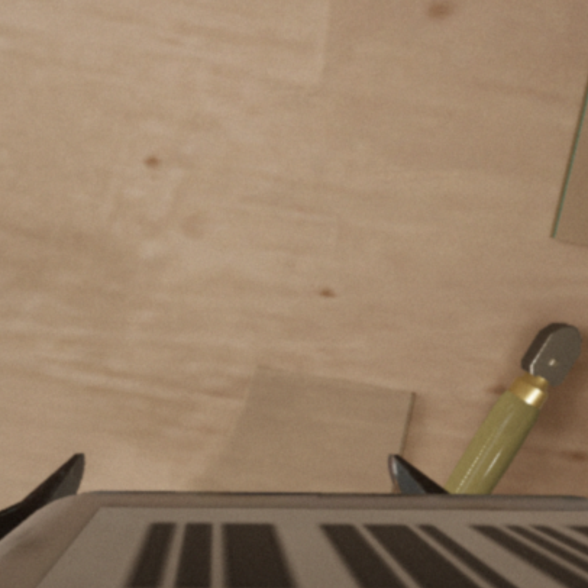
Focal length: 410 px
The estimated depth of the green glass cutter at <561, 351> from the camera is 20.7 cm.
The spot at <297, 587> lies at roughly 1.7 cm from the camera.
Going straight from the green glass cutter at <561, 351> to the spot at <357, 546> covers 21.2 cm.
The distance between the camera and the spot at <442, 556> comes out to 2.1 cm.
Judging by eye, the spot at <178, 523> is 2.2 cm from the camera.
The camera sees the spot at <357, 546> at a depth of 2.1 cm.
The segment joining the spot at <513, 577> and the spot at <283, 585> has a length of 0.9 cm.
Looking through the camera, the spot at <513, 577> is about 2.0 cm away.
